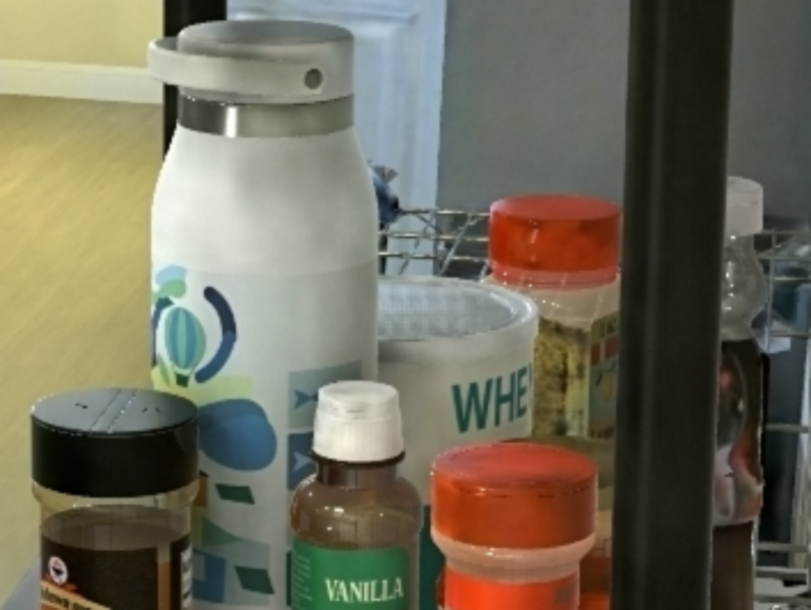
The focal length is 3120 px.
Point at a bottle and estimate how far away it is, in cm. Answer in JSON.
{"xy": [344, 585], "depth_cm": 100.9}
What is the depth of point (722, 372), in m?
1.33
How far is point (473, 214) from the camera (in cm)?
247.3
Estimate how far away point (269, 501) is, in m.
1.04
